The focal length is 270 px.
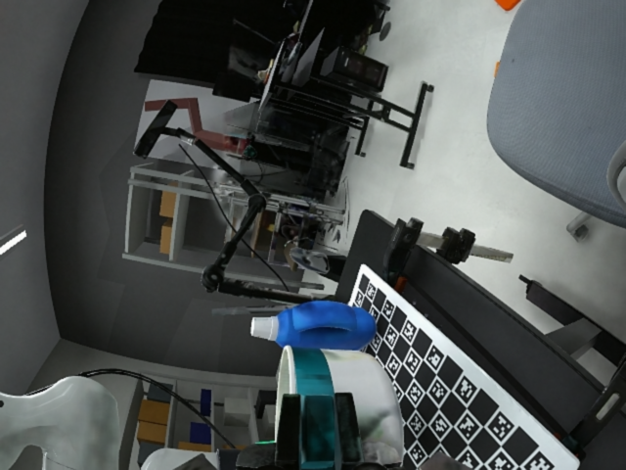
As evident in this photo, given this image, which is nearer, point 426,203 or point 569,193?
point 569,193

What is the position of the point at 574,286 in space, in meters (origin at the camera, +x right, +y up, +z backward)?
(0.846, -0.166, -0.580)

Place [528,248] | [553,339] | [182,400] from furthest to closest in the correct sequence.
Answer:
[528,248] > [182,400] > [553,339]

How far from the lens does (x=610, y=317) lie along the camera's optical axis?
0.428 meters

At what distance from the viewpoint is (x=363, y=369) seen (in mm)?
136

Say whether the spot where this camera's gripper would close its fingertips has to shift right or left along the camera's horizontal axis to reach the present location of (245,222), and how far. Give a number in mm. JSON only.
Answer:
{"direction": "left", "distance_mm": 136}

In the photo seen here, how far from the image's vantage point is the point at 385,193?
1833 mm

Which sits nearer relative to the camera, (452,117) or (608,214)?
(608,214)

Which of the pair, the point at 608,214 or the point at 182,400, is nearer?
the point at 608,214

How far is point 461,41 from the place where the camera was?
46.34 inches

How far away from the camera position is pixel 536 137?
0.342 metres

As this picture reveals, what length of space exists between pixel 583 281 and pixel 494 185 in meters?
0.566

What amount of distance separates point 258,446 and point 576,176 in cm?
49.5

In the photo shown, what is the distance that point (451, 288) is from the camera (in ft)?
0.832

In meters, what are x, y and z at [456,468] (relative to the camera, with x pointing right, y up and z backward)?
(0.037, -0.061, -0.045)

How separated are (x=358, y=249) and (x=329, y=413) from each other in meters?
0.387

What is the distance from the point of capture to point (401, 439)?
10.4 centimetres

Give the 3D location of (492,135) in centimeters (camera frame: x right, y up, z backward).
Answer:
(36.9, 20.4, -45.0)

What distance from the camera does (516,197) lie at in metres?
0.864

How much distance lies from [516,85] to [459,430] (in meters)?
0.576

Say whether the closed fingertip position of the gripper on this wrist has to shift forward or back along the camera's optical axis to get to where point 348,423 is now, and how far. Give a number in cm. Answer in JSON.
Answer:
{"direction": "back", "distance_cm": 2.0}

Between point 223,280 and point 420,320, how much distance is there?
1.137 ft

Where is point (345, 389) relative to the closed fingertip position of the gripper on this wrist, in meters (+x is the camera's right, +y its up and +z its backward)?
(0.014, -0.004, -0.024)

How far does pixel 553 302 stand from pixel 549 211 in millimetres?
337

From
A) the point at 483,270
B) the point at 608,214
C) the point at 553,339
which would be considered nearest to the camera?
the point at 608,214

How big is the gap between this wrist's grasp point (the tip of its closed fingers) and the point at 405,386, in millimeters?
151

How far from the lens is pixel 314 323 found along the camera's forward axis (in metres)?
0.237
